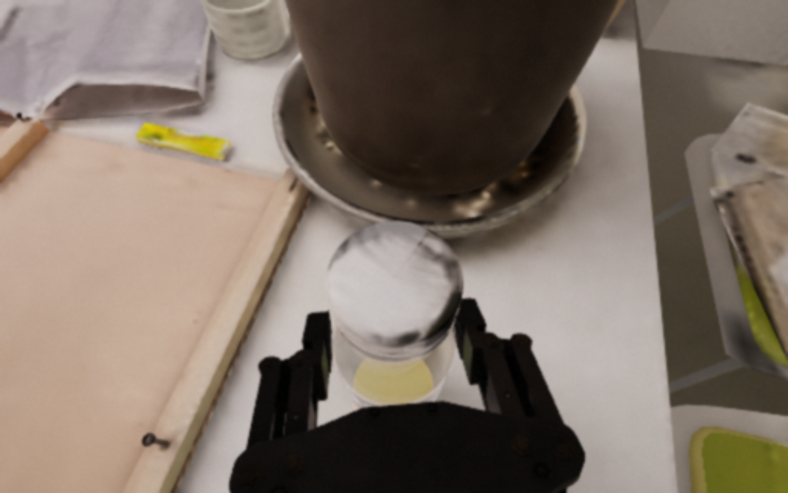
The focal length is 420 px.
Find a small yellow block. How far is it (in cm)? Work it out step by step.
Location: (197, 142)
Edge pixels: (138, 131), (229, 150)
Apparent size = √((229 − 138)² + (150 − 131)²) = 93 px
Real size ≈ 9.1 cm
Distance from the camera = focal length × real size / apparent size = 420 × 9.1 / 93 = 41.1 cm
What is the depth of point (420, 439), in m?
0.113
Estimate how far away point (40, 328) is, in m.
0.311
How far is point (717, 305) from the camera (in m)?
0.651
